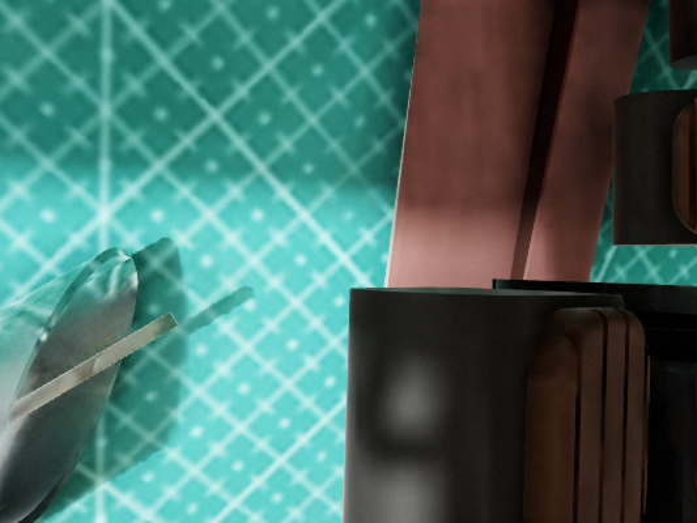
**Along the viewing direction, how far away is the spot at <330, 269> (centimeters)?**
12.0

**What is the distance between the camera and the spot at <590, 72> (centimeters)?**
10.7

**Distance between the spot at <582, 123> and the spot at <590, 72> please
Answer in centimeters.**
0.7

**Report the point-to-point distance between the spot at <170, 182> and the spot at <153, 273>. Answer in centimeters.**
1.3

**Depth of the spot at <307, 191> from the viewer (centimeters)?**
11.4

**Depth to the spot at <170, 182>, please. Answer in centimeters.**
10.7

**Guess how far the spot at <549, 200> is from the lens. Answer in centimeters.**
11.1

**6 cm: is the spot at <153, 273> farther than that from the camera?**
Yes.

